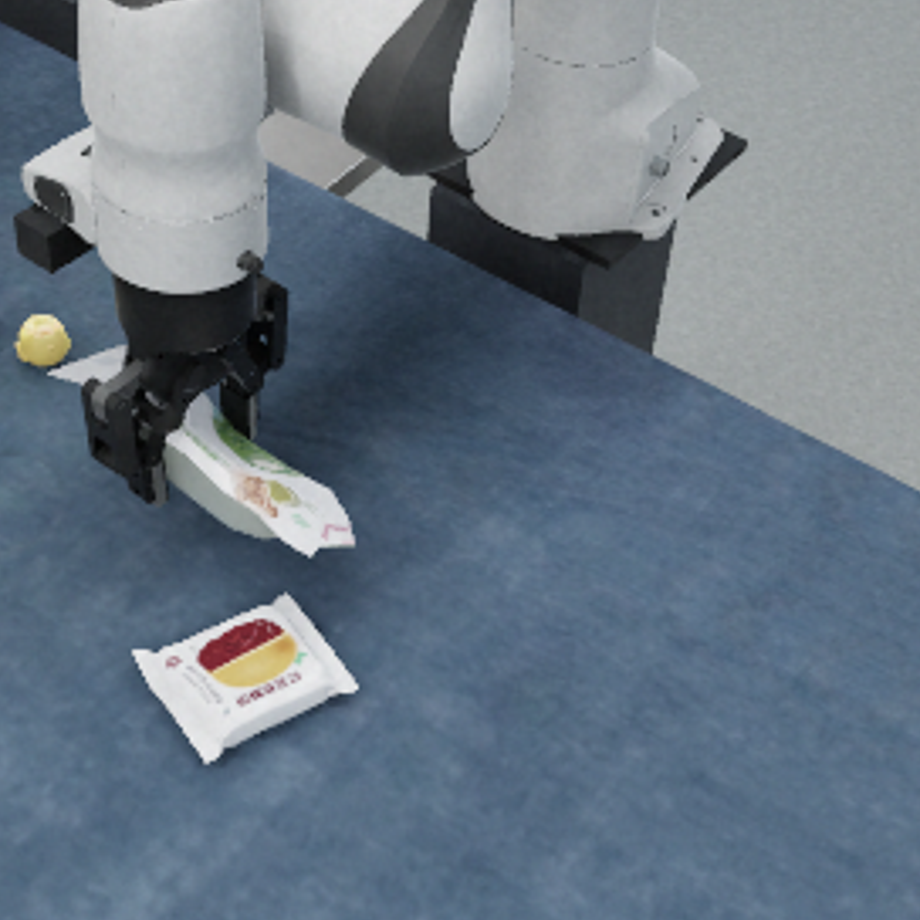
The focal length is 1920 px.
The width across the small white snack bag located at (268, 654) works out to 9.6 cm.
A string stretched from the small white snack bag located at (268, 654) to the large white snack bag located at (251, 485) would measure 9.9 cm.
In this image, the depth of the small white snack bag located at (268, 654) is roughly 109.1 cm.
